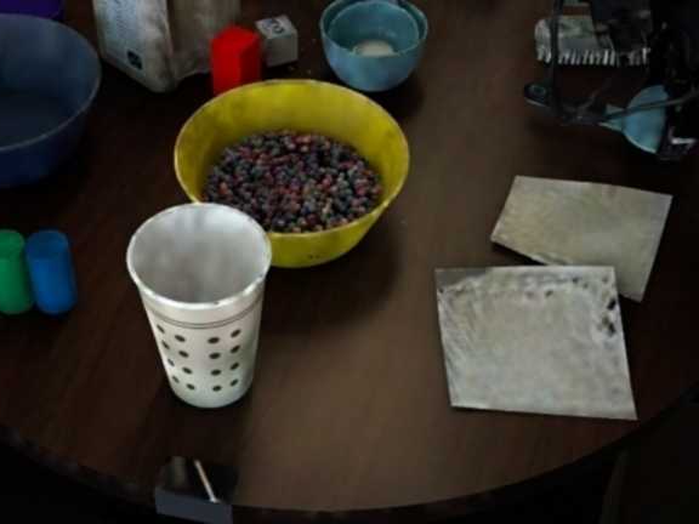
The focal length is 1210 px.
distance camera the white paper located at (x=624, y=221)
Options: 163 centimeters | 96 centimeters
=> 96 centimeters
what is distance between the green block located at (x=17, y=296) and the white patterned cup located at (x=186, y=255)
Options: 8 centimeters | 14 centimeters
=> 14 centimeters
Does the white patterned cup located at (x=186, y=255) or the yellow bowl located at (x=277, y=98) sit farther from the camera?
Options: the white patterned cup | the yellow bowl
=> the yellow bowl
Estimate the distance that separates the yellow bowl located at (x=277, y=98) and the white paper located at (x=624, y=221).
Options: 18 centimeters | 77 centimeters | 29 centimeters | 47 centimeters
=> 29 centimeters
Work out how far the green block located at (x=17, y=296) is from the camera's viewpoint.
Options: 252 centimeters | 86 centimeters | 50 centimeters | 147 centimeters
=> 86 centimeters
